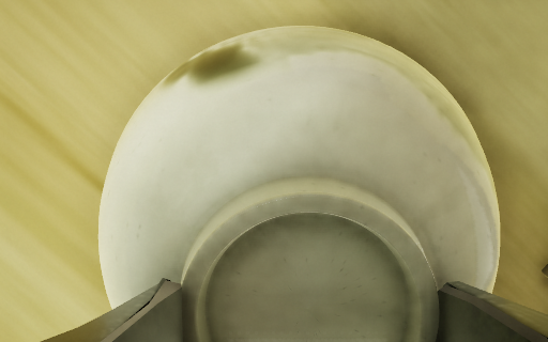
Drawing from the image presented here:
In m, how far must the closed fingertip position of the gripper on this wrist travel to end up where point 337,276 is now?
0.006

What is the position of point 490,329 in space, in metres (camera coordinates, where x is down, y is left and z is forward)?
(0.024, -0.033, 0.089)

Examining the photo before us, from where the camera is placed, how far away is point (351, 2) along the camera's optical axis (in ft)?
0.588

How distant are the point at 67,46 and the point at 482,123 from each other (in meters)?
0.133

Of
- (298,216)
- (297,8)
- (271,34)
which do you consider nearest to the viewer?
(298,216)

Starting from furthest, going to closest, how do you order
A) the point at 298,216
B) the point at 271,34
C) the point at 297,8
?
1. the point at 297,8
2. the point at 271,34
3. the point at 298,216

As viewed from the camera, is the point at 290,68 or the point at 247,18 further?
the point at 247,18

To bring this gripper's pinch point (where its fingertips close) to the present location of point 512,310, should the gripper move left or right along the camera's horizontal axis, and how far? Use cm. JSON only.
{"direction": "right", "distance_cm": 3.0}

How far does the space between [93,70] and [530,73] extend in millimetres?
137

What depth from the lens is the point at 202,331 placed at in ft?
0.392

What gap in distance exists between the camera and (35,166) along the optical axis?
192 mm

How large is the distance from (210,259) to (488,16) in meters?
0.121

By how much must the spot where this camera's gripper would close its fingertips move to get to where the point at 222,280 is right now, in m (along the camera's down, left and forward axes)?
(0.001, 0.018, 0.001)

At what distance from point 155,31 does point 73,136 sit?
0.043m

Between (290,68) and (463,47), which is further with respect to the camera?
(463,47)

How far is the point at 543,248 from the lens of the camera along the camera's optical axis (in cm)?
19.4

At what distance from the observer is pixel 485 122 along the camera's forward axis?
18.6cm

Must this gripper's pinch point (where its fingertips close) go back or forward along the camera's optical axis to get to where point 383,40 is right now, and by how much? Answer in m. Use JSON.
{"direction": "forward", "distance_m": 0.063}

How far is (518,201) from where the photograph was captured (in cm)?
19.1

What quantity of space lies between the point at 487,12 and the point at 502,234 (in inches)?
2.83

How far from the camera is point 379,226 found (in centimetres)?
11.2

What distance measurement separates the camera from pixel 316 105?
12.6 centimetres

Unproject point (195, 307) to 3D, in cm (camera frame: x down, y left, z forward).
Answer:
(2.7, 1.6, 11.6)

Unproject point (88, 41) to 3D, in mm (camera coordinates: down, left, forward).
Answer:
(-41, 58, 183)

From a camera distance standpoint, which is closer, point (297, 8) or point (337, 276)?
point (337, 276)

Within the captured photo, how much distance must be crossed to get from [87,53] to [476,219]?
0.413 feet

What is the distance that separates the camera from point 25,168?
0.630 feet
